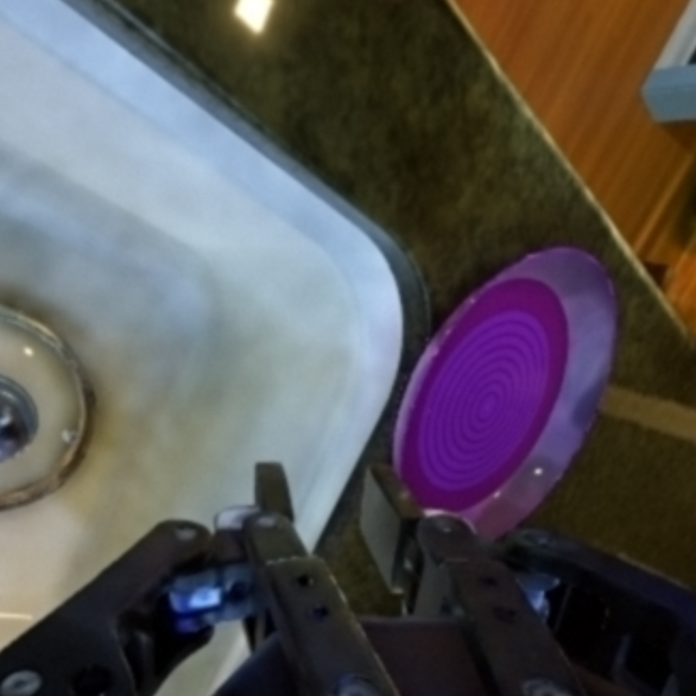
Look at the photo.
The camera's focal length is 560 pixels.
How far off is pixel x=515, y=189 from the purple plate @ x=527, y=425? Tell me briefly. Around 15.4 centimetres, point to point.
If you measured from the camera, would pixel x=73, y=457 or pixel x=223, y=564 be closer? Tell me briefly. Closer: pixel x=223, y=564
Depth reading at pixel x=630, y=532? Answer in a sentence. Pixel x=630, y=532 sits about 59.8 centimetres away.
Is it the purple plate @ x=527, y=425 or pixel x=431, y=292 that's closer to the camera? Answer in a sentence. Pixel x=431, y=292 is the nearer one.
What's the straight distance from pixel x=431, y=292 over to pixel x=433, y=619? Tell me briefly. 23.6 centimetres
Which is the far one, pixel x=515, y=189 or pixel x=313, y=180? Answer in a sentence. It's pixel x=515, y=189.
